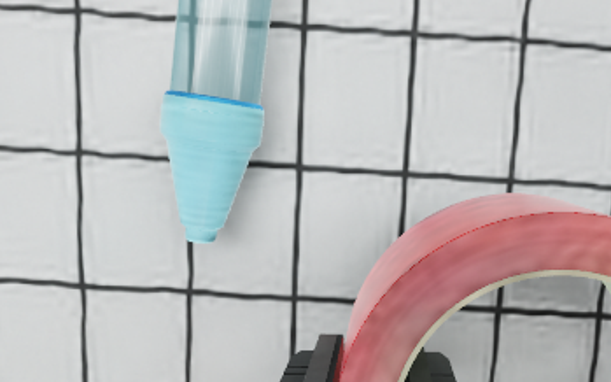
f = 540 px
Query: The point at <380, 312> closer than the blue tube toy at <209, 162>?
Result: Yes.
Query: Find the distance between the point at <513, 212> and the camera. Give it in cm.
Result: 11.6
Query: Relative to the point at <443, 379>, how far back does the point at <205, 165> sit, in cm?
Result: 4.1
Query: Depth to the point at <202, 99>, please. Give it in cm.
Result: 16.2
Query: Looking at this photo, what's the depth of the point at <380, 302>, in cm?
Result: 11.6
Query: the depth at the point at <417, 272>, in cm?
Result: 11.4
